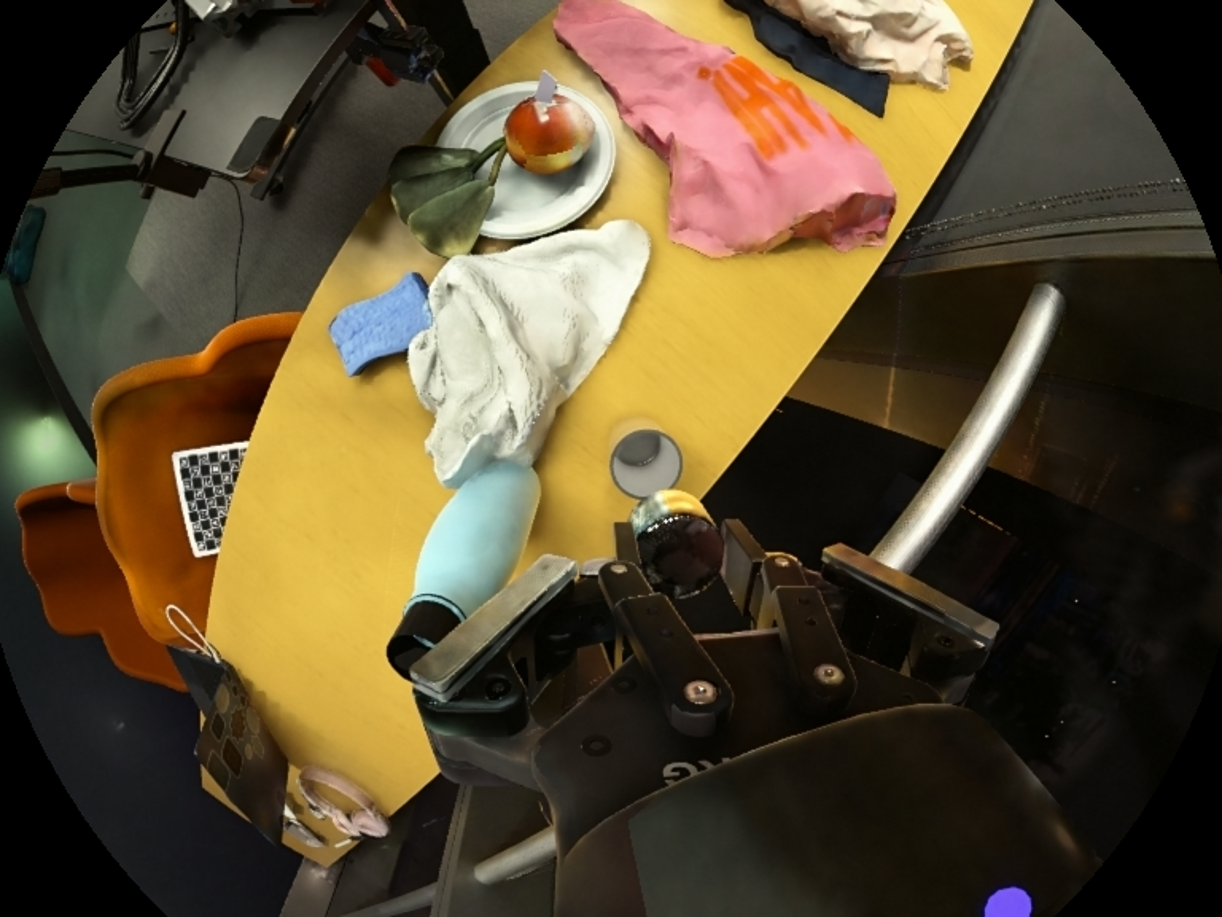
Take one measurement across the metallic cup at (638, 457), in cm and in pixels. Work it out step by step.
Physical span ≈ 5.7 cm
Opposite edges: (609, 457), (682, 457)
Span in pixels = 682 − 609 = 73 px
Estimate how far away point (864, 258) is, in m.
0.38
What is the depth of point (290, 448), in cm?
40.6
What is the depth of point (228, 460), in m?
0.55
